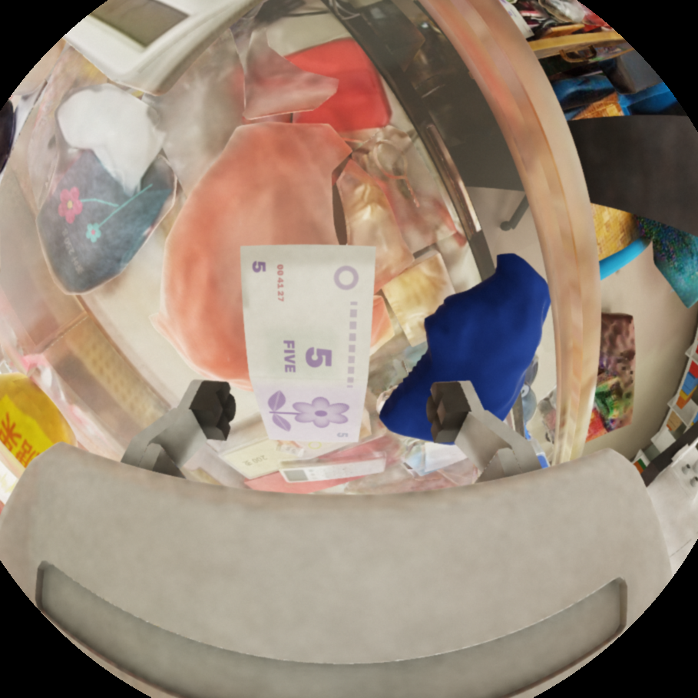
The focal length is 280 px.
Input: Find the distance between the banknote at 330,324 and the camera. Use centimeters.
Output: 13.5 centimeters
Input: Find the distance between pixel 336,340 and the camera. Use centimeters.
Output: 13.8 centimeters
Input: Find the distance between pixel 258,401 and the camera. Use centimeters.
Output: 15.9 centimeters
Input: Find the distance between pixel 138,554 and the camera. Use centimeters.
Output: 3.8 centimeters
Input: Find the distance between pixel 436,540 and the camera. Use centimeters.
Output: 4.7 centimeters
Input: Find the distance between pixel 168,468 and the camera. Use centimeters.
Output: 7.2 centimeters
